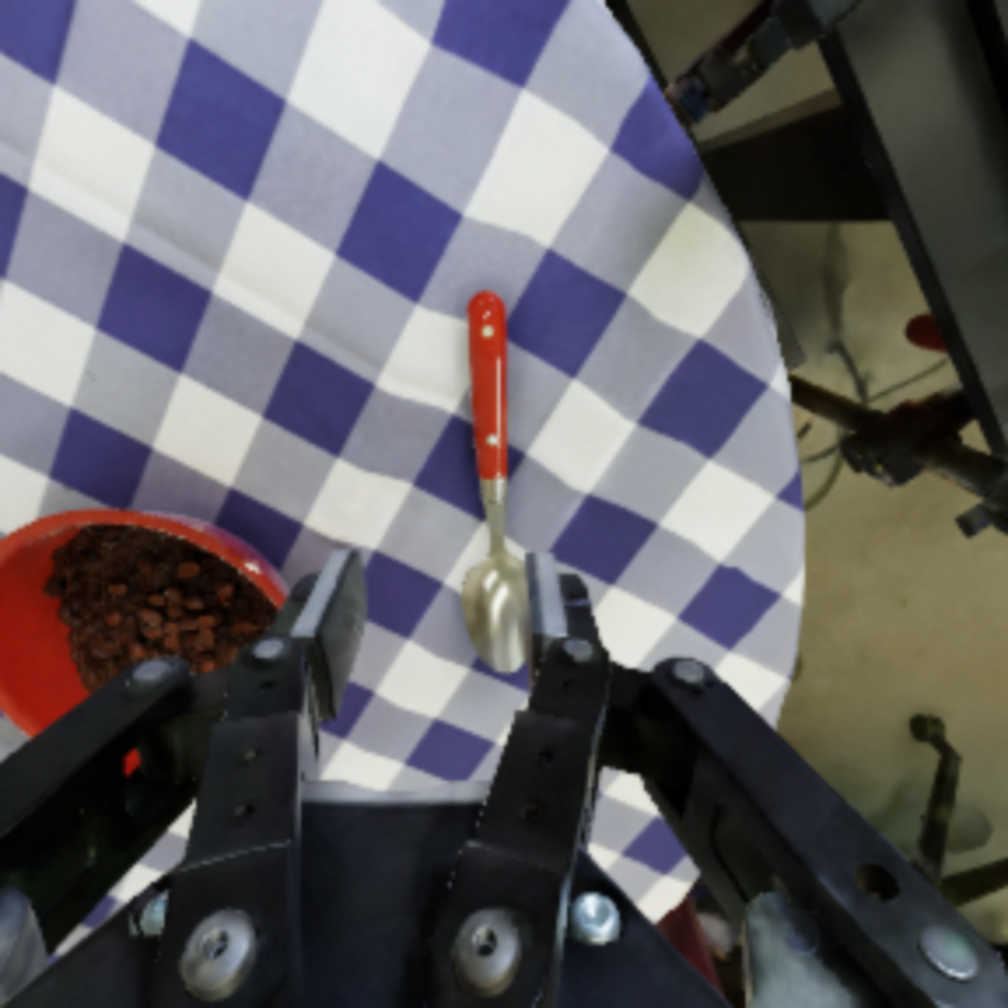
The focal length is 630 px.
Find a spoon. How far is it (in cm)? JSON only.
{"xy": [491, 638], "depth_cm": 34.0}
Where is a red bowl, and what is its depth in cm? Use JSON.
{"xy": [36, 687], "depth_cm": 32.2}
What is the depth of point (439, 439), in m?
0.311
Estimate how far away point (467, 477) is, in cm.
32.0
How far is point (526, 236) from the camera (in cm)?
27.4
